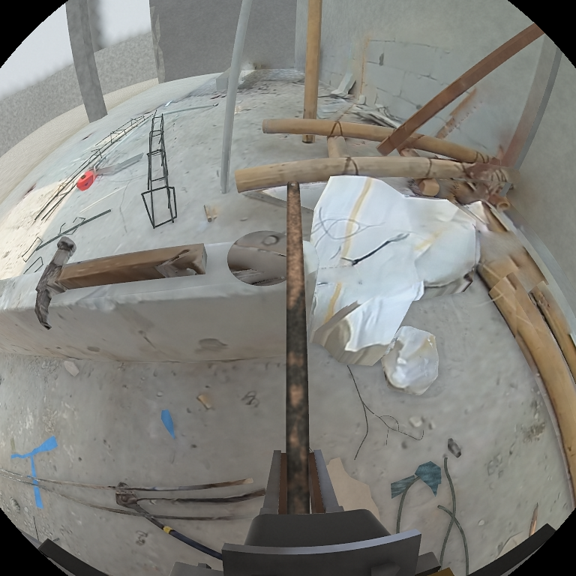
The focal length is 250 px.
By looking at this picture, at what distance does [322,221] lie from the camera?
0.47 m

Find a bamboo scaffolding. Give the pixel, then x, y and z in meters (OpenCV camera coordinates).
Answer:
(425, 169), at (0.361, -0.310, 0.536)

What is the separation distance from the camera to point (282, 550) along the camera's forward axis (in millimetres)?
20

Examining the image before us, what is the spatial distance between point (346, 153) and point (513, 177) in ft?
2.02

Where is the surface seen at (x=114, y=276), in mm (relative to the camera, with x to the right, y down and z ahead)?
(-191, -13, 228)

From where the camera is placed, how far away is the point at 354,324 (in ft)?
1.25

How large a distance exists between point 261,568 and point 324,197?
0.53 metres

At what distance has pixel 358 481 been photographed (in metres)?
0.28

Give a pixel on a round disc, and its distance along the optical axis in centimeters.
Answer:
(253,256), 26.1 centimeters

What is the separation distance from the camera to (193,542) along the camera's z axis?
20.4 centimetres

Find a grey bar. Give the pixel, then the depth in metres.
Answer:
(235, 67), 0.447 metres

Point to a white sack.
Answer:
[350,229]

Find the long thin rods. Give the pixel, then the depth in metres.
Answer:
(213, 517), 0.227 metres

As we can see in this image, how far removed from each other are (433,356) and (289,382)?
344mm

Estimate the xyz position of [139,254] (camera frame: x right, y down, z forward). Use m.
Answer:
(-0.161, -0.036, 0.238)

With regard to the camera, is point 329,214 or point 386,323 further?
point 329,214

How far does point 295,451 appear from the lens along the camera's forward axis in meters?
0.11

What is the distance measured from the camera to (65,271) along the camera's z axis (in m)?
0.22

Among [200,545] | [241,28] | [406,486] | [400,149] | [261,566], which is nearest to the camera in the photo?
[261,566]

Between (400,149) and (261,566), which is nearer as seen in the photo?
(261,566)

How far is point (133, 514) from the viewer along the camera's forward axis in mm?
209

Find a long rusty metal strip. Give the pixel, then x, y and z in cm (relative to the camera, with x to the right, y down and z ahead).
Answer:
[296,436], at (0.4, 7.6, 11.3)

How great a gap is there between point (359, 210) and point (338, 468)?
1.539 ft
